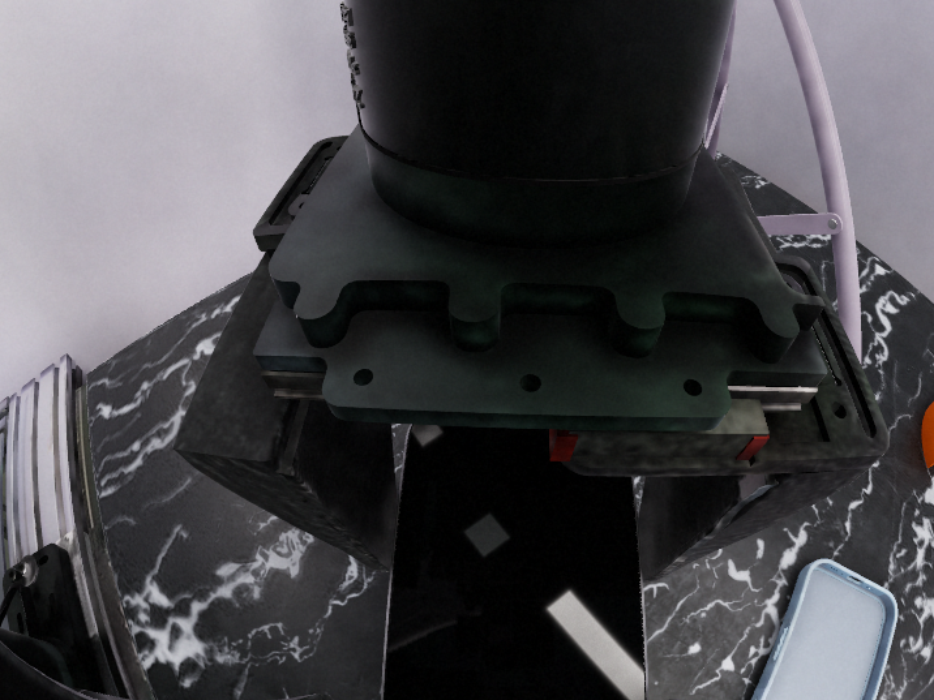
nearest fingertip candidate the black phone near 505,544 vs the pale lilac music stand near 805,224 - the black phone
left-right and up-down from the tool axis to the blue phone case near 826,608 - 176 mm to the right, 69 mm down
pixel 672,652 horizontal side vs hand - right
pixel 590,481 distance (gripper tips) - 68 mm
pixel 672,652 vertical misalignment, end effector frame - 77 mm down
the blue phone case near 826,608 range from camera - 195 mm
